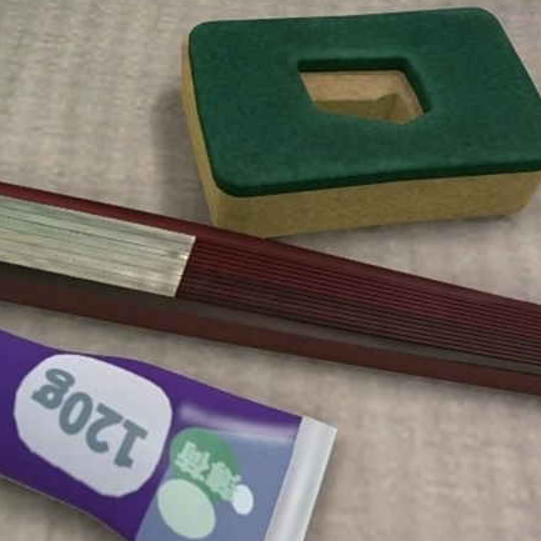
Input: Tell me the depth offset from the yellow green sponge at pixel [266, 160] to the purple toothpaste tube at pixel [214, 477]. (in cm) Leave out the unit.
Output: -2.9
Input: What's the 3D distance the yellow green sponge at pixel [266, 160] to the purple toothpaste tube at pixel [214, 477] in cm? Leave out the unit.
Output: 8.8
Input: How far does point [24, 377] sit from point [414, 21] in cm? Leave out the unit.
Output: 16.7
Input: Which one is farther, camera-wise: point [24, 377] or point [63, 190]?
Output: point [63, 190]
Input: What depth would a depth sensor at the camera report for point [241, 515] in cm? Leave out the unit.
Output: 18.4
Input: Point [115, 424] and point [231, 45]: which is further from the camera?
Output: point [231, 45]
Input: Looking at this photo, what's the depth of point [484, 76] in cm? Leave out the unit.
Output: 24.0
